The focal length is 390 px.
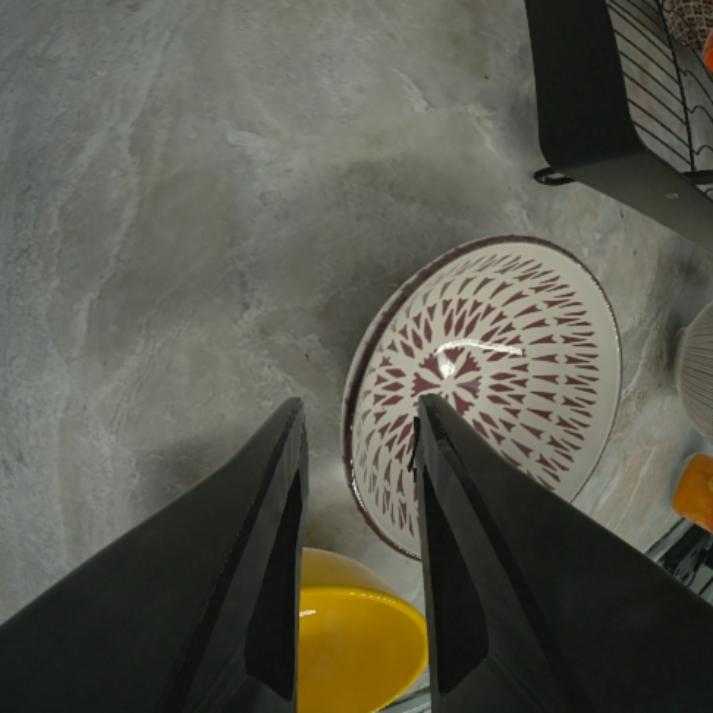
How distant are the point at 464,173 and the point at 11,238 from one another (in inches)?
7.83

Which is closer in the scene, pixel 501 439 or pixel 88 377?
pixel 88 377

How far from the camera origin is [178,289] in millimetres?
136

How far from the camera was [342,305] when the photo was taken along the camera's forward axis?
154 millimetres

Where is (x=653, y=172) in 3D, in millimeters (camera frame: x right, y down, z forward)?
(118, -74, 111)

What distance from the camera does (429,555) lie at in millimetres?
67

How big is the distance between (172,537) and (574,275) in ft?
0.441

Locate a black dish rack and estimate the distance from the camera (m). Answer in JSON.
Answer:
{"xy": [581, 28], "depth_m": 0.100}

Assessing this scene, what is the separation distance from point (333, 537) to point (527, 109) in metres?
0.238

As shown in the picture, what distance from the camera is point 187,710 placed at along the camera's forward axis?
0.016 meters

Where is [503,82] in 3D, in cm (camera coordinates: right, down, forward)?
(7.5, -14.0, 15.5)

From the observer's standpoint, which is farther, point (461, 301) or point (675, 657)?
point (461, 301)

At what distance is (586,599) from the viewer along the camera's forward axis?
0.080ft

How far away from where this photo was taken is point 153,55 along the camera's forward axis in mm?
112

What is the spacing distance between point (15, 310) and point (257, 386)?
0.365 ft

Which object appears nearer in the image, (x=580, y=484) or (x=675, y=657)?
(x=675, y=657)

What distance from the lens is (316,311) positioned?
0.152m

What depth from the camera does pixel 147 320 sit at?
0.440ft
